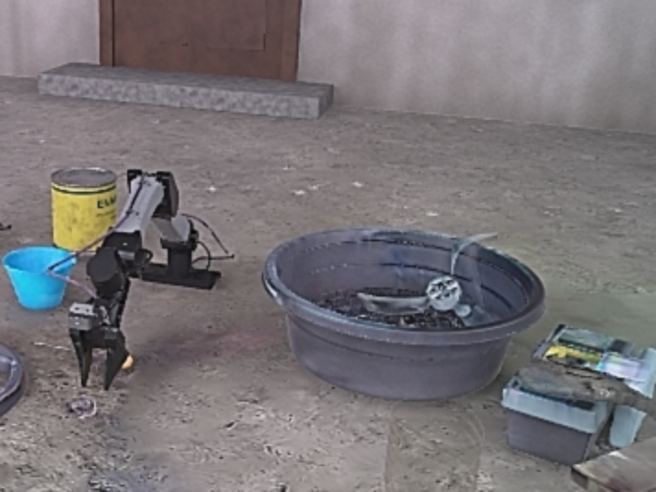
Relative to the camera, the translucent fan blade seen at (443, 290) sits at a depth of seven feet.
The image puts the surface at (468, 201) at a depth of ten feet.
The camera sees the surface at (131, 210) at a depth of six feet.
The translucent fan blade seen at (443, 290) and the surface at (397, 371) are one foot apart.
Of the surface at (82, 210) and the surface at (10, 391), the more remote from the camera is the surface at (82, 210).
